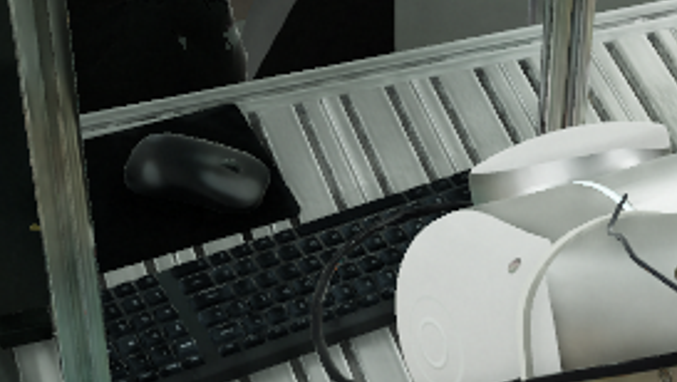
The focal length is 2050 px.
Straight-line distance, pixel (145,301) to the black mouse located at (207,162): 0.14 meters.
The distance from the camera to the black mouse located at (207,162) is 1.63 meters.
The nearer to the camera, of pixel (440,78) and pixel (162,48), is pixel (440,78).
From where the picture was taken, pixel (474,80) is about 1.75 meters away.
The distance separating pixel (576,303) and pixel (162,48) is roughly 1.31 meters.
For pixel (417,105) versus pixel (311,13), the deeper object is pixel (311,13).
